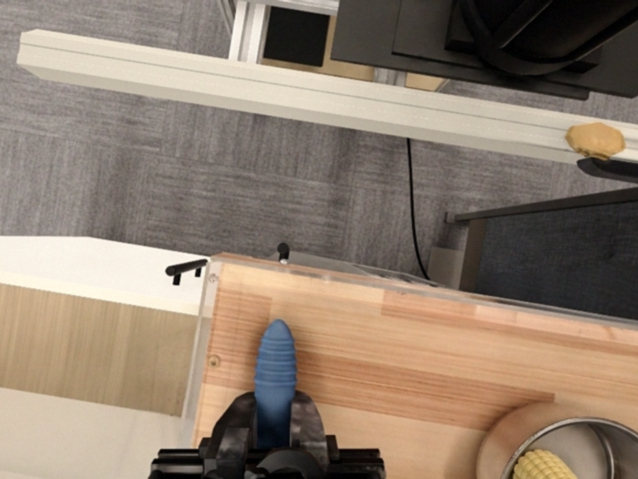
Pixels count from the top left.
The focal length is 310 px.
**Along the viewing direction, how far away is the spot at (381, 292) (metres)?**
0.194

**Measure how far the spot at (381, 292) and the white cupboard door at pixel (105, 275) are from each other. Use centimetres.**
32.8

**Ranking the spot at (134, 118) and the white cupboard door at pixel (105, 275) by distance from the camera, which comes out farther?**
spot at (134, 118)

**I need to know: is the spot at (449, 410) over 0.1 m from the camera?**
yes

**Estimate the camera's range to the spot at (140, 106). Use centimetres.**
75.8

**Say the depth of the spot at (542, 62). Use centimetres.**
18.0

